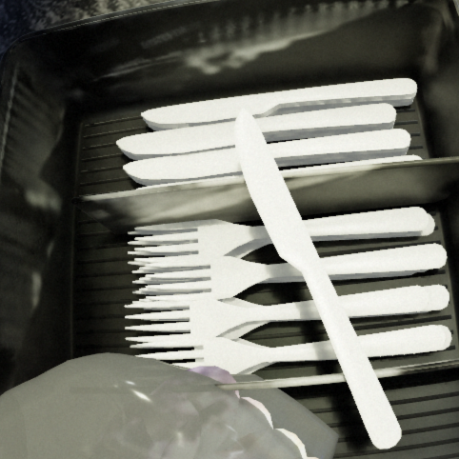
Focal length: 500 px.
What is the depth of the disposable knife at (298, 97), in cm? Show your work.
Actual span ≈ 15.4 cm
Endpoints: (145, 119), (415, 82)
Span in the image = √((415 - 145)² + (119 - 82)²) = 273 px
Distance = focal length · actual span / span in the image = 500 · 15.4 / 273 = 28.2 cm
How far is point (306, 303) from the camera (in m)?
0.24
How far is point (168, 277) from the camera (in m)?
0.25
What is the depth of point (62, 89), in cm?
26.9
